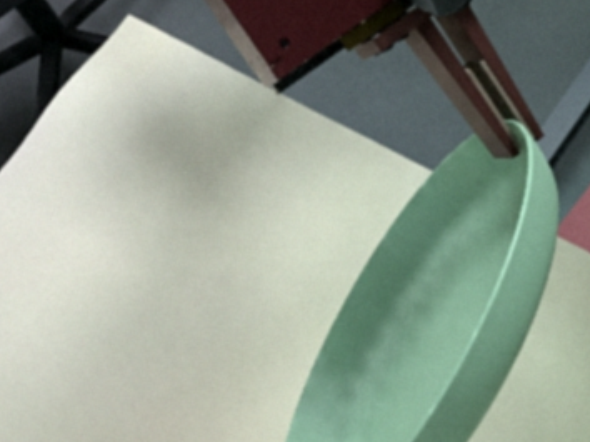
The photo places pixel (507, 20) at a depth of 1.78 m.
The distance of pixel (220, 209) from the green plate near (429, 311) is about 0.37 m.
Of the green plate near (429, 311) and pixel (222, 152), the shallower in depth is the green plate near (429, 311).
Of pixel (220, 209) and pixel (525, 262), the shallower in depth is pixel (525, 262).
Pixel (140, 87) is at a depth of 0.89 m.
